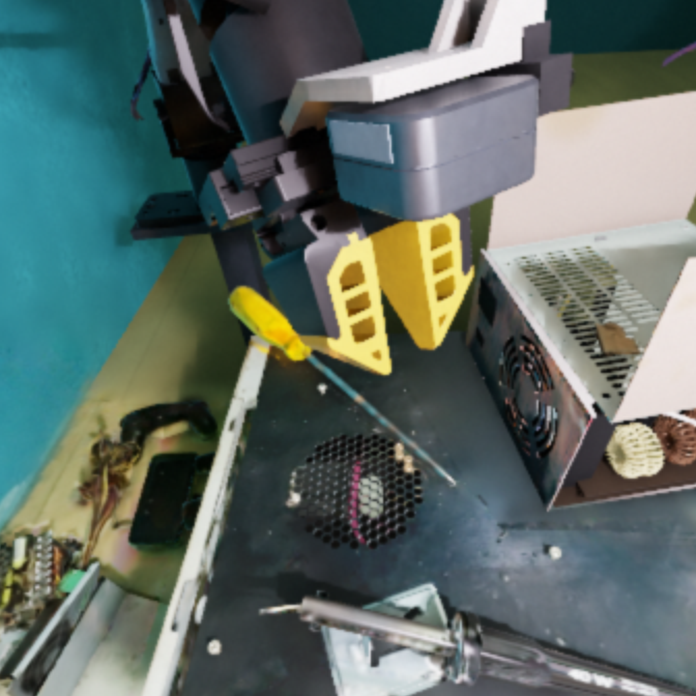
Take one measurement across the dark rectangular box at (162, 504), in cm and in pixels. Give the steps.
True span ~ 16.0 cm
Endpoints: (154, 548), (173, 453)
Span in the image = sqrt((173 - 154)**2 + (548 - 453)**2) = 97 px
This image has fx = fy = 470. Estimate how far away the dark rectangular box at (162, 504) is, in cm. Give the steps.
Depth = focal length * true span / span in the image = 470 * 16.0 / 97 = 77.5 cm
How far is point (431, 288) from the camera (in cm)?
19.3
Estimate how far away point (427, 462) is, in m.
0.293
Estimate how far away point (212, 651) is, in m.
0.224
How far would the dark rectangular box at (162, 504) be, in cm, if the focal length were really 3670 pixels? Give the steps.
Depth = focal length * true span / span in the image = 3670 * 16.0 / 97 = 605.4 cm
